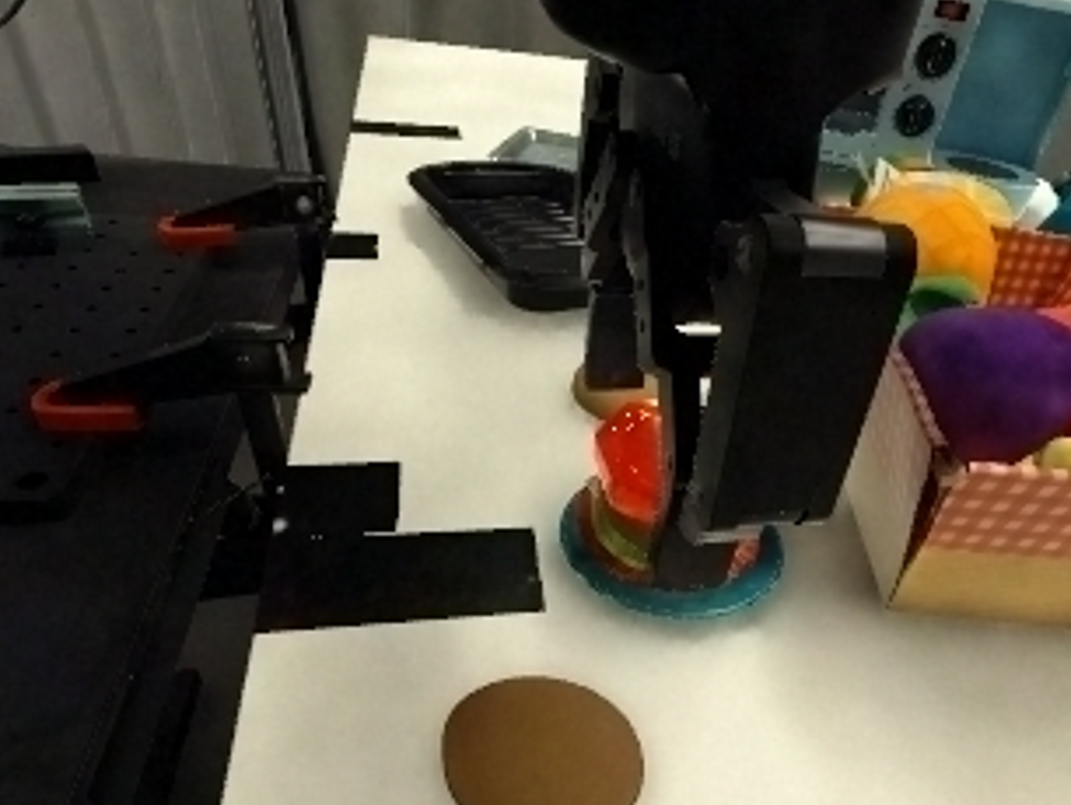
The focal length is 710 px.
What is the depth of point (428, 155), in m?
0.708
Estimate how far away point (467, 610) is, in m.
0.278
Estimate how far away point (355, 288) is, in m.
0.471
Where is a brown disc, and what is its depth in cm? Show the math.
Position in the image: (561, 792)
Edge pixels: (441, 763), (643, 763)
Span in pixels = 643 - 441 = 202 px
Real span ≈ 6.5 cm
Distance = focal length * real span / span in pixels = 710 * 6.5 / 202 = 22.8 cm
